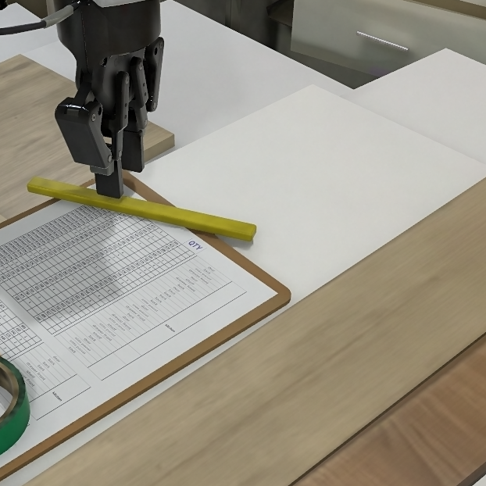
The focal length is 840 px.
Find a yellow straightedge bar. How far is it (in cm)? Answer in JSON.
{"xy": [179, 218], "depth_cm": 68.9}
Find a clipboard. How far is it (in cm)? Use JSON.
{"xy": [144, 301], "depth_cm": 62.9}
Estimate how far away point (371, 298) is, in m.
0.60
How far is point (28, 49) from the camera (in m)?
1.40
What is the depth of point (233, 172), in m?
0.76
